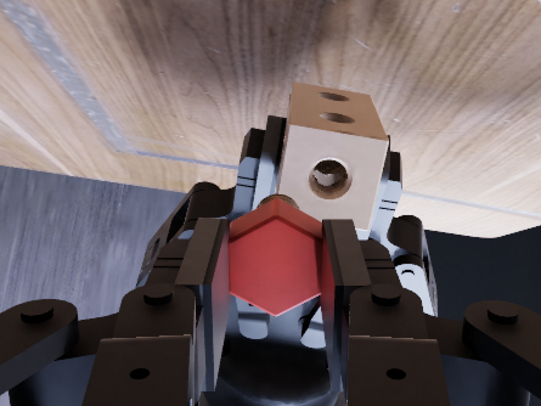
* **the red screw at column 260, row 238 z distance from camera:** 6.1 inches.
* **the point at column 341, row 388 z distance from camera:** 5.2 inches.
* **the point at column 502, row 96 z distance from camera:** 15.8 inches.
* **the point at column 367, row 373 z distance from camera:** 3.4 inches.
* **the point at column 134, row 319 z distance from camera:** 4.4 inches.
